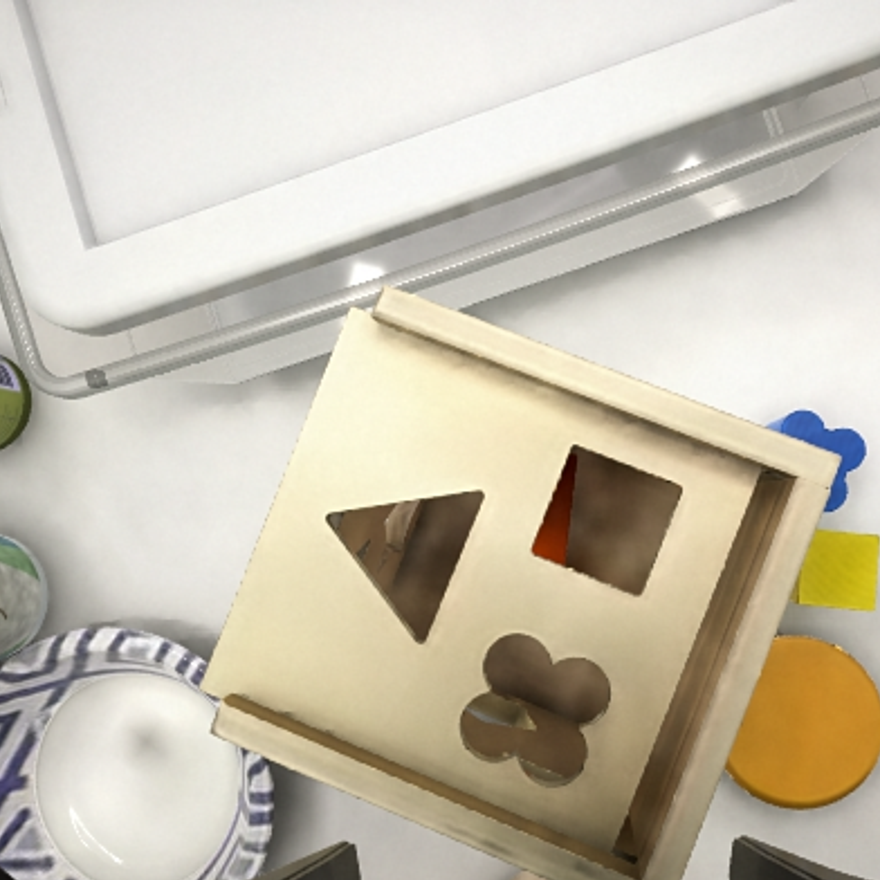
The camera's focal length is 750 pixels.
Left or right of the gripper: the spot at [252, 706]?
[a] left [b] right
[a] left

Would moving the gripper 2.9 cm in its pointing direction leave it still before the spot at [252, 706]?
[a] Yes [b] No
[a] Yes

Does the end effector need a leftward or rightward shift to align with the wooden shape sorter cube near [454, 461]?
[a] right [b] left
[b] left

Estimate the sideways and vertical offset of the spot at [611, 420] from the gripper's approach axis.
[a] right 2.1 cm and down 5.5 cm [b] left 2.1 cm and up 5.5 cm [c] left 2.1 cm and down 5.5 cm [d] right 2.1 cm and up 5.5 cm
[d] right 2.1 cm and up 5.5 cm

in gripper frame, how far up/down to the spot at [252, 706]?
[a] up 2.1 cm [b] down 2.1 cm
[b] down 2.1 cm

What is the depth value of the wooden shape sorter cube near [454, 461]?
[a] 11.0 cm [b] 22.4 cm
[b] 22.4 cm

